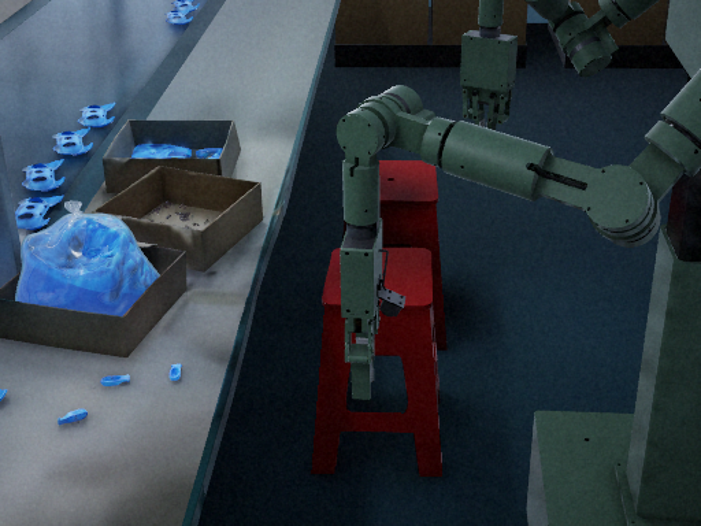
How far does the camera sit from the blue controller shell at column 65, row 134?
2.53 metres
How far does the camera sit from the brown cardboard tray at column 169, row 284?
1.77 metres
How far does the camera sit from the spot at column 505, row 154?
1.13 metres
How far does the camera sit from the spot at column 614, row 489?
1.98 metres
